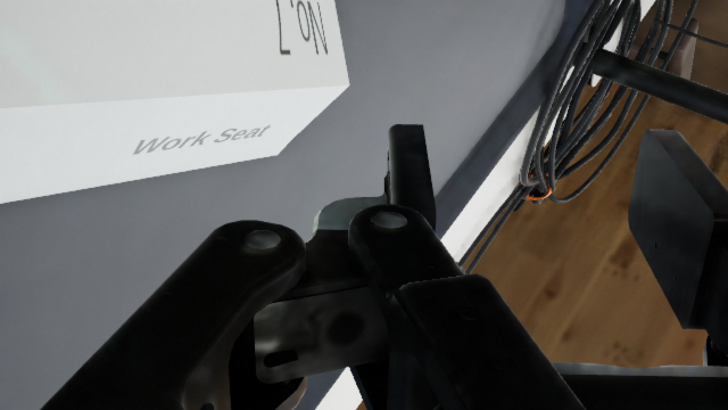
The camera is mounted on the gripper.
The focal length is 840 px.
Query: which is deeper point (18, 275) or point (539, 96)
Result: Point (539, 96).
Query: Can you tell if point (428, 265) is more than 24 cm away from the camera?
Result: No.
Query: Can you measure point (236, 1) to point (428, 265), in cm?
Result: 24.4 cm.
Query: Point (349, 190) vs point (712, 245): is the first one nearer the camera?
Result: No.
Query: Give me the range from the camera to point (236, 1). (in cm)
Result: 33.0 cm.
Query: How far is point (191, 403) from me, looking through this camera, in cm?
Result: 9.4 cm.
Query: How far do you reckon point (539, 96) is from point (191, 403), in cm?
Result: 64.3 cm.
Query: Please compute the straight-line distance between point (712, 245) and point (18, 275). (in cm)
Result: 25.6 cm.
